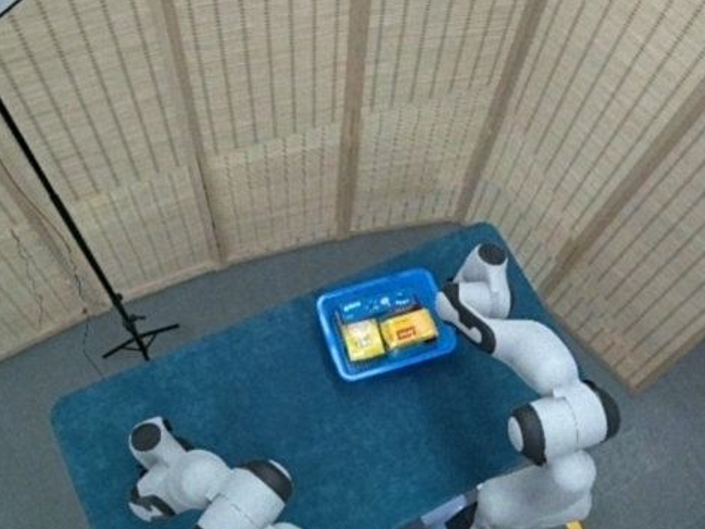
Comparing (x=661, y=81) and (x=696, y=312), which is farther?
(x=696, y=312)

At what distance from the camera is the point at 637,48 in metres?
1.969

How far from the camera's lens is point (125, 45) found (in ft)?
6.269

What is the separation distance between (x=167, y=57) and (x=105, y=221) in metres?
0.721

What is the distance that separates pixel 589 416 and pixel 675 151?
1017 millimetres

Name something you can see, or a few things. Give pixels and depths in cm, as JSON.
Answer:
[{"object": "long blue box", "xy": [403, 295], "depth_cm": 213.7}, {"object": "yellow snack pack", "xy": [397, 337], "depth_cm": 208.6}]

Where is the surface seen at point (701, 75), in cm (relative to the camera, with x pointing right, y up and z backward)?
(87.3, 47.4, -185.6)

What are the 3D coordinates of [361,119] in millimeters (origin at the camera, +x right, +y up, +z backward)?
(31, 476, -2502)

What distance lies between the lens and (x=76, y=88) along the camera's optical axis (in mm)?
1962

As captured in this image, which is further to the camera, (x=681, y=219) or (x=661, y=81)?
(x=681, y=219)

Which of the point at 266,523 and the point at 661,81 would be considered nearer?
the point at 266,523

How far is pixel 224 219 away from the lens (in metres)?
2.803

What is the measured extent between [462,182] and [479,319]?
59.13 inches

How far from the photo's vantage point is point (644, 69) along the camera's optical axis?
1.990 metres

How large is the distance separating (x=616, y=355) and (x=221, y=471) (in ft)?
6.451

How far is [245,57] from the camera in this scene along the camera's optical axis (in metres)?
2.090

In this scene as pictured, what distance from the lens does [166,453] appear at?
1.687 metres

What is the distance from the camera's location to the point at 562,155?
8.099 feet
